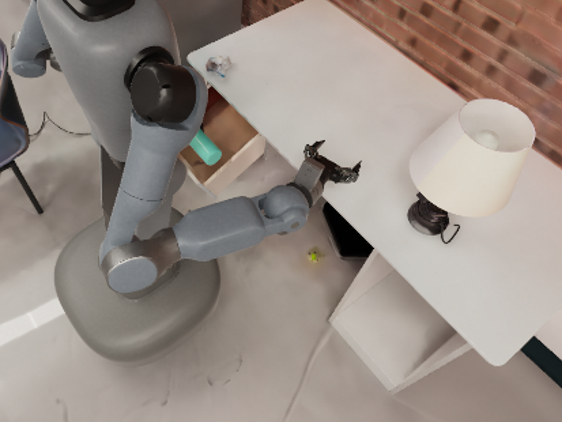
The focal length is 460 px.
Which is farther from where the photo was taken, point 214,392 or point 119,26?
point 214,392

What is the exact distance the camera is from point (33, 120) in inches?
87.71

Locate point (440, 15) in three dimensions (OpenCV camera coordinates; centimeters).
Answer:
(47.6, -60.1, 148.3)

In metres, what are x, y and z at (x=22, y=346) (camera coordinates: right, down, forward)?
(-0.989, 0.517, 1.670)

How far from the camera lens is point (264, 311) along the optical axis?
188.1cm

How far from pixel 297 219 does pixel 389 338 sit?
1.01 metres

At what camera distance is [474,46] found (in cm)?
146.2

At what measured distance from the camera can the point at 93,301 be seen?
1.53m

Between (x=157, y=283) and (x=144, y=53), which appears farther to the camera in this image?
(x=157, y=283)

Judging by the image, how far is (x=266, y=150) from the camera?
1.60 meters

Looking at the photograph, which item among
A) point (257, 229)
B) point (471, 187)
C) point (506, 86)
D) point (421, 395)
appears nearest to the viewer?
point (257, 229)

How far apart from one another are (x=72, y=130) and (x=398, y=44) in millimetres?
1575

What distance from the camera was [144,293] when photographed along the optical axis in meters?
1.54

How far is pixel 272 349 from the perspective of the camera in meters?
1.81

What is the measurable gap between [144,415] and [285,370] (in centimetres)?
53.0

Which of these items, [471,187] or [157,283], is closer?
[471,187]

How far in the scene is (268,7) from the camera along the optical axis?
6.732 ft

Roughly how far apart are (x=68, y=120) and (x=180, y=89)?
180.0cm

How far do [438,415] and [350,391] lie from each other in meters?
0.31

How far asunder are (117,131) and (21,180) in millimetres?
1069

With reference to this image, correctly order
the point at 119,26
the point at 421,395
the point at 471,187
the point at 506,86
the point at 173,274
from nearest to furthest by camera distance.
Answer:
1. the point at 119,26
2. the point at 471,187
3. the point at 506,86
4. the point at 173,274
5. the point at 421,395

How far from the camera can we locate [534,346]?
1.93 m

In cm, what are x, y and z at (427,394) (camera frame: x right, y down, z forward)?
(51.4, 66.0, 180.9)
